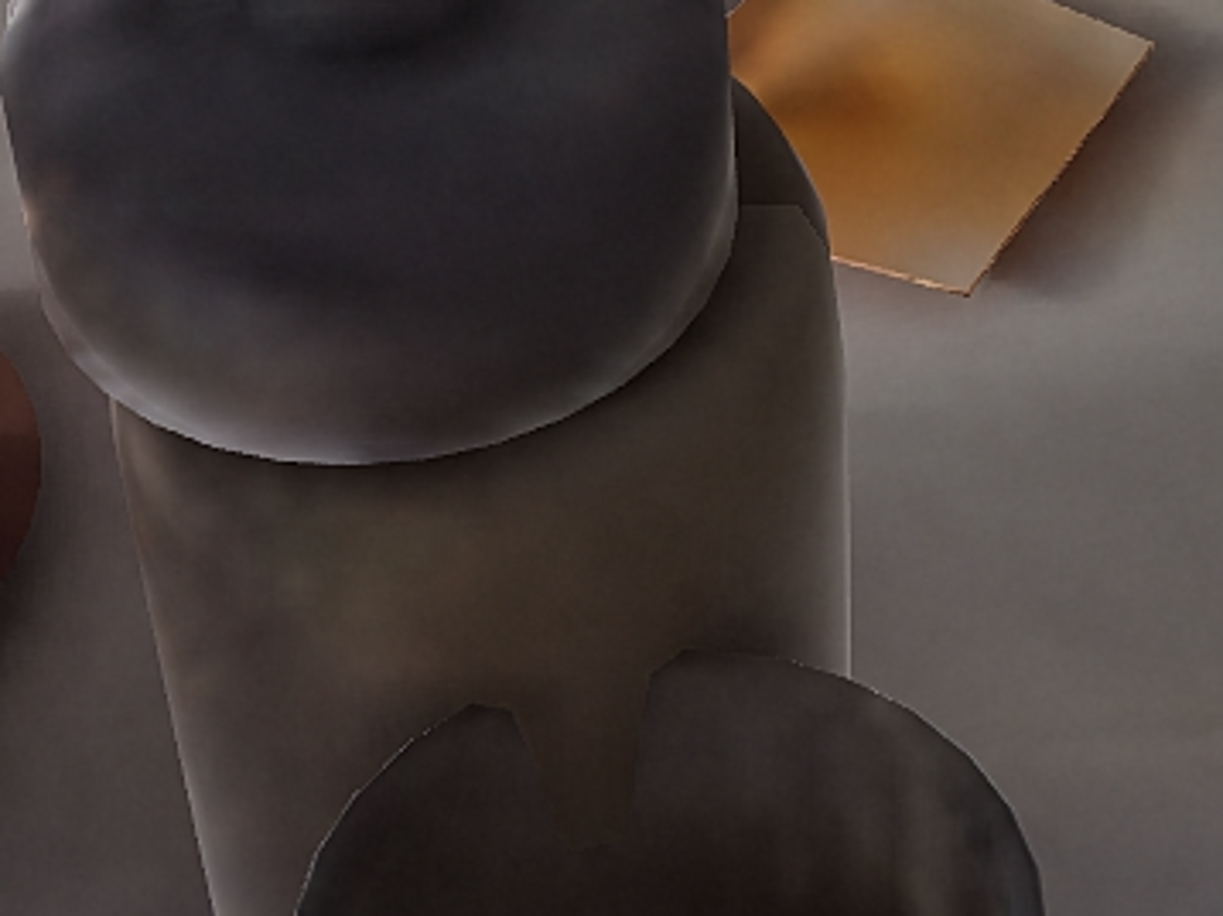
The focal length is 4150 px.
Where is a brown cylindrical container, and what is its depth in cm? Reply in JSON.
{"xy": [438, 469], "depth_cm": 38.0}
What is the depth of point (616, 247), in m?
0.374
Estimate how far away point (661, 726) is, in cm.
40.3
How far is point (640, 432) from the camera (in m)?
0.384
